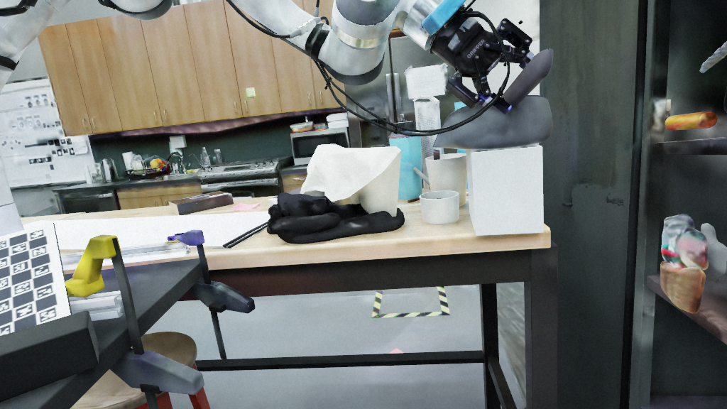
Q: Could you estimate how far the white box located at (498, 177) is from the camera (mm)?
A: 654
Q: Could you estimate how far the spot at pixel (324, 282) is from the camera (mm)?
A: 776
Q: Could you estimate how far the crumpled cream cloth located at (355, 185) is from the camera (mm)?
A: 785
